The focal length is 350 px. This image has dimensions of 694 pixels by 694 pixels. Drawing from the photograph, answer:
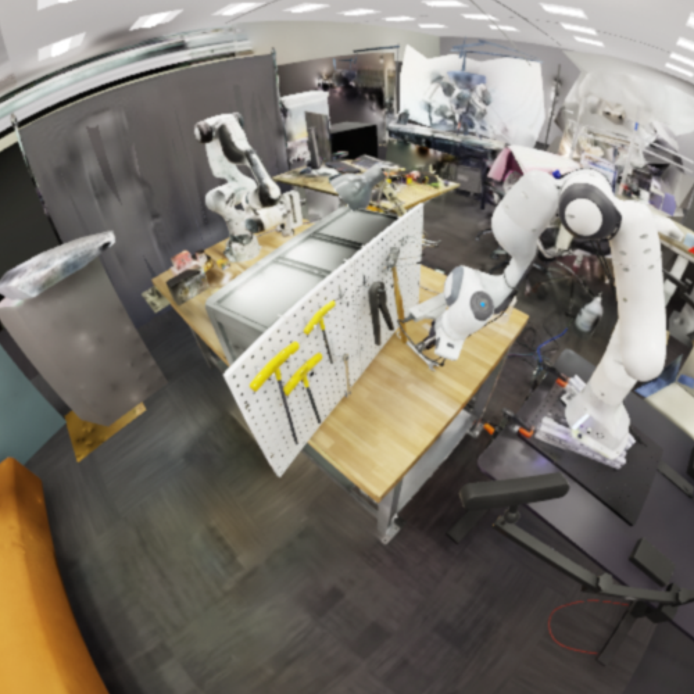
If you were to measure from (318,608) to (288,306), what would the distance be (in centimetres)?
124.4

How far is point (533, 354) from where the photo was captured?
204.3cm

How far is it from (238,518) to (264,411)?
42.29 inches

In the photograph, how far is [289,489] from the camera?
1549mm

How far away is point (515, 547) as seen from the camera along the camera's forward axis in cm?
124.3

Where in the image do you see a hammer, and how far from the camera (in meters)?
(394, 251), 0.894 meters

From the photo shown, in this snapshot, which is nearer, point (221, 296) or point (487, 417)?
point (221, 296)

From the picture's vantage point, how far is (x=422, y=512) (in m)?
1.424

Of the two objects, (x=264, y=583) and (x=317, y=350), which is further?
(x=264, y=583)

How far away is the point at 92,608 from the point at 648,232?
7.951ft

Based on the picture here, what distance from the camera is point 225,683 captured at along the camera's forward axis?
87.3cm

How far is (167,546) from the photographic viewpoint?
1.321 meters

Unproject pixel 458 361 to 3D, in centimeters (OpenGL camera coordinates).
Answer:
(36.2, -4.7, -108.0)

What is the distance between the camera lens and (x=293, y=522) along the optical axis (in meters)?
1.428

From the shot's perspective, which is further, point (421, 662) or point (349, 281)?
point (421, 662)

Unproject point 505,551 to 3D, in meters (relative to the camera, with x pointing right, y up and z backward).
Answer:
(0.709, -0.911, -1.238)

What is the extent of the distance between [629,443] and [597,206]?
716mm

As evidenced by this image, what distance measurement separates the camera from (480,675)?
0.858m
